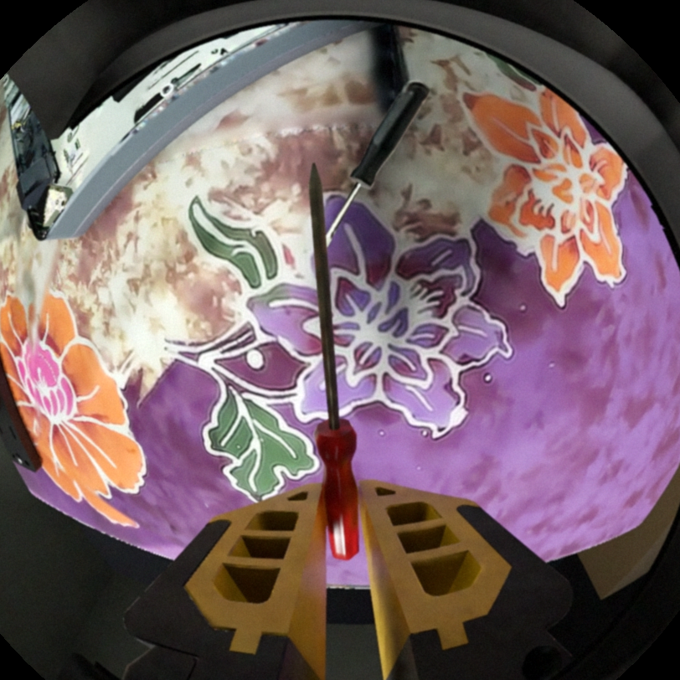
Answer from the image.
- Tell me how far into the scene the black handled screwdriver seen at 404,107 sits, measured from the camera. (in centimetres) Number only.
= 8
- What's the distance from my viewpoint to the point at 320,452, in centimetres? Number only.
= 7
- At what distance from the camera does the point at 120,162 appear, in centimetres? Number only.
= 8
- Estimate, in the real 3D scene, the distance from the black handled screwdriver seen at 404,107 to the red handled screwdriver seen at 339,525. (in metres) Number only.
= 0.14
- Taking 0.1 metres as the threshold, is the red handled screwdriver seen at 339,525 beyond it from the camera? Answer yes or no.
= No
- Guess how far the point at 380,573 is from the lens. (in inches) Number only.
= 2
